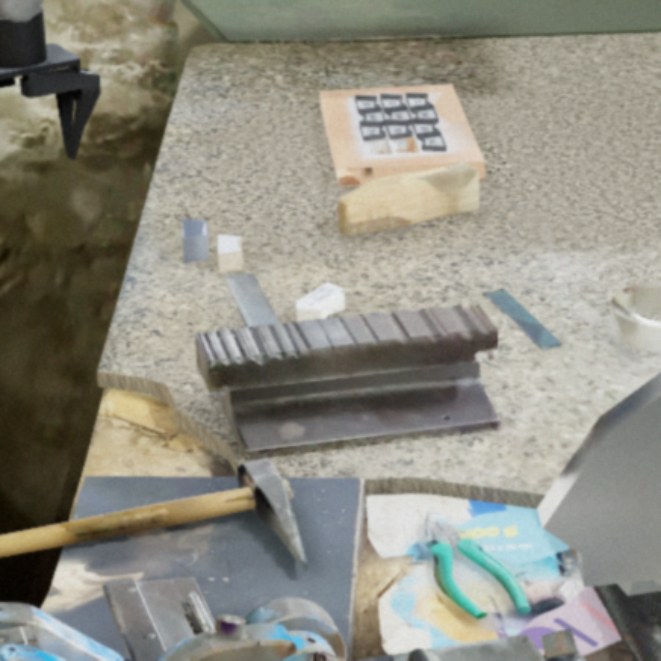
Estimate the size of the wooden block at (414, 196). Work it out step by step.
Physical size ~ 13.9 cm
Edges: (337, 214), (479, 182)
Size in the image = sqrt((479 - 337)**2 + (214 - 182)**2) = 146 px
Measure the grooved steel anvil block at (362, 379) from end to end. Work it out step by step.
Physical size ~ 19.9 cm
Edges: (216, 397), (479, 366)
Size in the image = sqrt((479 - 216)**2 + (397 - 366)**2) = 265 px
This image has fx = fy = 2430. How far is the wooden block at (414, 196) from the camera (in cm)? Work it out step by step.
Distance from the camera = focal length * physical size / size in the image = 2430 * 13.9 / 146 = 231.3 cm
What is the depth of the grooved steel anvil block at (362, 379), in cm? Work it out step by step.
Distance from the camera = focal length * physical size / size in the image = 2430 * 19.9 / 265 = 182.5 cm
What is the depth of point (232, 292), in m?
2.072
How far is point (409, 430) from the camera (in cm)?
177.9
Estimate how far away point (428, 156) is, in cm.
233.6
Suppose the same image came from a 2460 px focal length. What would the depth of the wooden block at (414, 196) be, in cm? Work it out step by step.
Distance from the camera = focal length * physical size / size in the image = 2460 * 13.9 / 146 = 234.2 cm
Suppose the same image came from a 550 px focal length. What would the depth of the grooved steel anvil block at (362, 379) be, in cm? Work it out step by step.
Distance from the camera = focal length * physical size / size in the image = 550 * 19.9 / 265 = 41.3 cm
